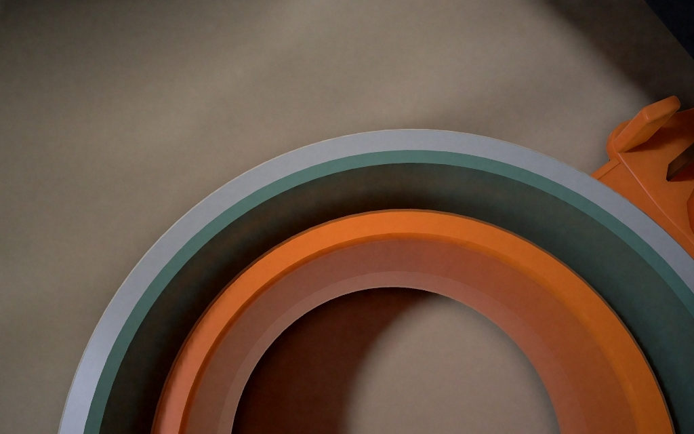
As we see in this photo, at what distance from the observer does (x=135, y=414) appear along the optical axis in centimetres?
8.7

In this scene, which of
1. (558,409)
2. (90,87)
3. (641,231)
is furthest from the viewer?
(90,87)

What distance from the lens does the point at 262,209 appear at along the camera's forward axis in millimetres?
86

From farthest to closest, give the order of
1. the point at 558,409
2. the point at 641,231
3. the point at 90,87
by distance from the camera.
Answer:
1. the point at 90,87
2. the point at 558,409
3. the point at 641,231

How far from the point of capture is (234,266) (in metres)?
0.097

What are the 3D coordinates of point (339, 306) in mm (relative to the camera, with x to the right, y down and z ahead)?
(-1, 19, 132)

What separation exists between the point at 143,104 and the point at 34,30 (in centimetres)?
3.5

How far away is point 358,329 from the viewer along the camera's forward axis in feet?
0.429

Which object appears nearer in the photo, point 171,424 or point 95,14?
point 171,424

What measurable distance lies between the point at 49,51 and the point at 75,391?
0.100 m

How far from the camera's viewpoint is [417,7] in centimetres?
14.3

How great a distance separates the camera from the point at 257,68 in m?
0.142

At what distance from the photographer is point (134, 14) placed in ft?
0.494

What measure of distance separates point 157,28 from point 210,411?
0.307 ft

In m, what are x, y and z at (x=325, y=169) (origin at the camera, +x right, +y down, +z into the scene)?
(-0.003, -0.006, 0.085)

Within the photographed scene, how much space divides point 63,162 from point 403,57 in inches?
3.07

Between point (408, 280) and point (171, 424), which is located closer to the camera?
point (171, 424)

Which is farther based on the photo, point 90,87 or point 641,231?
point 90,87

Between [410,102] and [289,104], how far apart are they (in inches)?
1.05

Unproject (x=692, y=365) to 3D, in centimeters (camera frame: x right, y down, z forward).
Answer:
(4.5, 1.9, 8.2)

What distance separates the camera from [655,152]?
0.136m

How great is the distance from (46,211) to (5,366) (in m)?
0.032

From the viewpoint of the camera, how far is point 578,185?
0.272 ft
